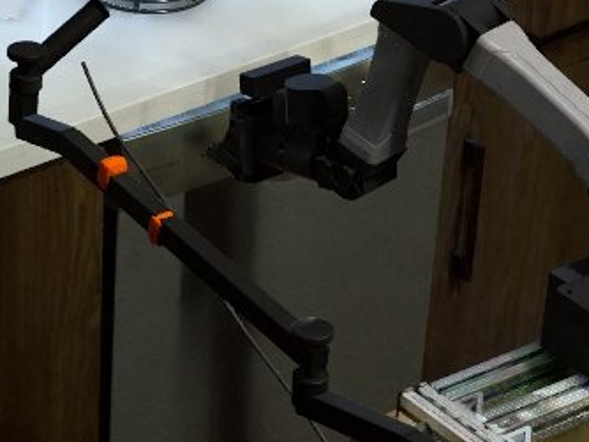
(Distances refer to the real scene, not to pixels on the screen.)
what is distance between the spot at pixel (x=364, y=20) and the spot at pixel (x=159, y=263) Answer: 1.4 ft.
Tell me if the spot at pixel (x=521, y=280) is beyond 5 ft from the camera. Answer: Yes.
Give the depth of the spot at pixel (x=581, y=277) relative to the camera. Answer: 8.9 ft.
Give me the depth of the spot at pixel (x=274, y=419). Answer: 11.2 ft.
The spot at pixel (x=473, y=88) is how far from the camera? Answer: 11.4 ft.
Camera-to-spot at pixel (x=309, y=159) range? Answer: 9.6 ft.
